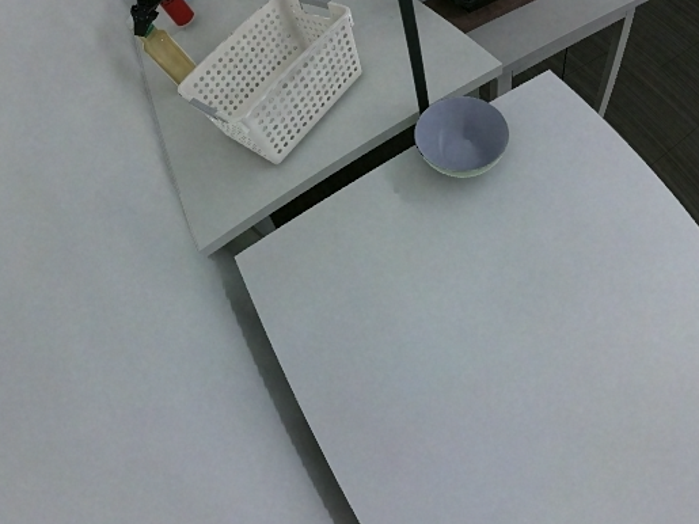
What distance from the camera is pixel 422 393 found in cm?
49.0

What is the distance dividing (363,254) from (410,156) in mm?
166

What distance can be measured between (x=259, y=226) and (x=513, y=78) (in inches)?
44.67

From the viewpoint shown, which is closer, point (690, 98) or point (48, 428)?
point (48, 428)

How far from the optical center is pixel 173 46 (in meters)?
0.736

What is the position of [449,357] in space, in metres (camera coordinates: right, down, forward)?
(0.122, 0.117, 0.496)

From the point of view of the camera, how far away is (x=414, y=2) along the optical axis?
740 mm

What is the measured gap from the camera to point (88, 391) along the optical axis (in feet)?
0.873

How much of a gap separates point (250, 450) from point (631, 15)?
1.168 metres

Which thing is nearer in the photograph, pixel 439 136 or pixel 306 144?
pixel 439 136

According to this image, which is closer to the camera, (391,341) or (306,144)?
(391,341)

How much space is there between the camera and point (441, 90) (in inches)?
25.22

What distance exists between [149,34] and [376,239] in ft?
2.035

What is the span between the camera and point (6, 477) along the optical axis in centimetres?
15.6

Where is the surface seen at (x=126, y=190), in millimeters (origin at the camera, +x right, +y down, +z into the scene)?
(-307, -97, 519)

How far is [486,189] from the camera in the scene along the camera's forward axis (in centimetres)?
55.8

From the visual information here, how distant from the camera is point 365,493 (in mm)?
463
